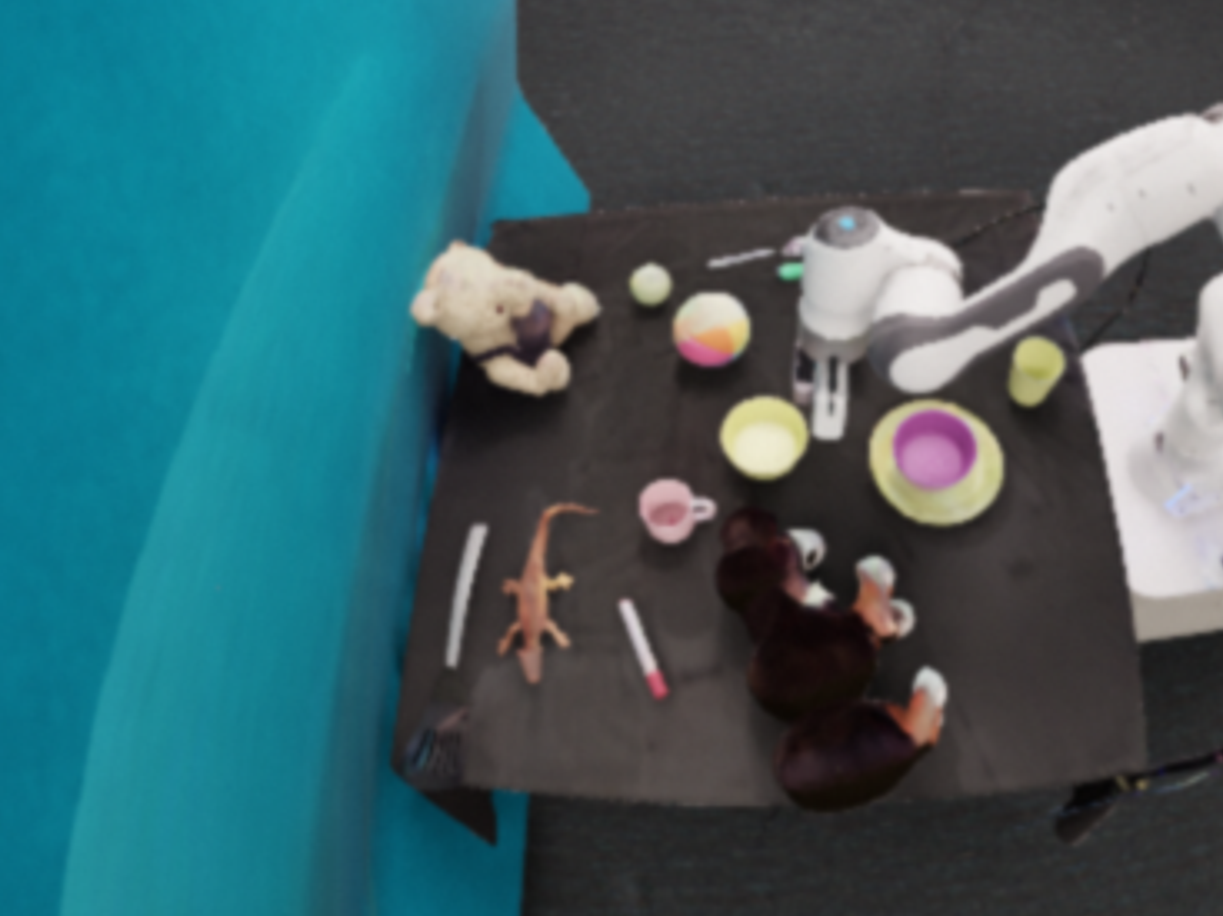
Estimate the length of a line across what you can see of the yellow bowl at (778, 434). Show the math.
True span ~ 11.5 cm
Edge pixels: (736, 464), (794, 406)
Span in the image = sqrt((794 - 736)**2 + (464 - 406)**2) = 82 px
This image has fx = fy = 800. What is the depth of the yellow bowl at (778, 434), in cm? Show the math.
Distance from the camera = focal length * true span / span in the image = 800 * 11.5 / 82 = 112.2 cm
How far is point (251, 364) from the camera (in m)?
0.670
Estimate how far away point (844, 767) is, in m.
0.748
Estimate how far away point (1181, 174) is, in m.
0.596
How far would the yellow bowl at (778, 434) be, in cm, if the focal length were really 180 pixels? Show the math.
Distance from the camera = focal length * true span / span in the image = 180 * 11.5 / 82 = 25.2 cm
